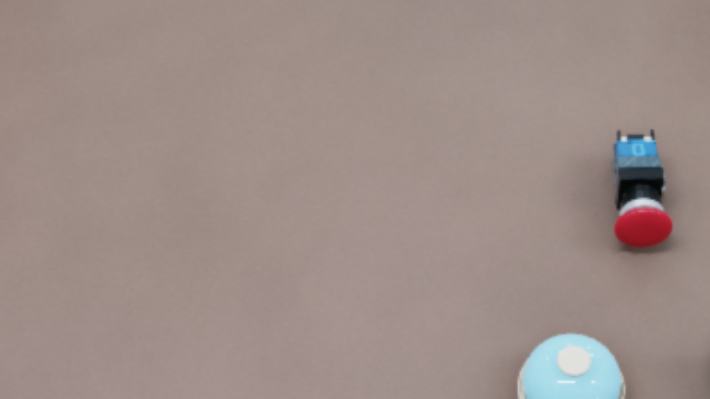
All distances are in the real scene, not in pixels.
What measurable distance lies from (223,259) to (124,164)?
0.113m

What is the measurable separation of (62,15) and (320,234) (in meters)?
0.295

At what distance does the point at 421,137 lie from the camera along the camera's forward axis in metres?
1.013

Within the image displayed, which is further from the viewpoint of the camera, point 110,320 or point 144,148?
point 144,148

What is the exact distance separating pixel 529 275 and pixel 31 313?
0.327m

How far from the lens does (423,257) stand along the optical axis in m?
0.952

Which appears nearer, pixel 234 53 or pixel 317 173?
pixel 317 173

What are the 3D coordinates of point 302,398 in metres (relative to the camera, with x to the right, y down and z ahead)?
(-0.032, 0.124, 0.898)

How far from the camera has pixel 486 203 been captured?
0.974 meters

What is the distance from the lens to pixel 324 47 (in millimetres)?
1070

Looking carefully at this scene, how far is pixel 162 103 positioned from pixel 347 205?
16.8cm

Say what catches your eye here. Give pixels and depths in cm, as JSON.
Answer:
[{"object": "blue bell", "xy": [561, 383], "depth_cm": 84.5}]

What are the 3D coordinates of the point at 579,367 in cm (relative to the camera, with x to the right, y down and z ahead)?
(13.3, 10.0, 84.4)

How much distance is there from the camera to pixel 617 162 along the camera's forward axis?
0.941m

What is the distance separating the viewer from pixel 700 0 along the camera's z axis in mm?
1071

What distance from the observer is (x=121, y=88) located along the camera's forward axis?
1.060 metres

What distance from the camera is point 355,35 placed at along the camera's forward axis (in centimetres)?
107.5
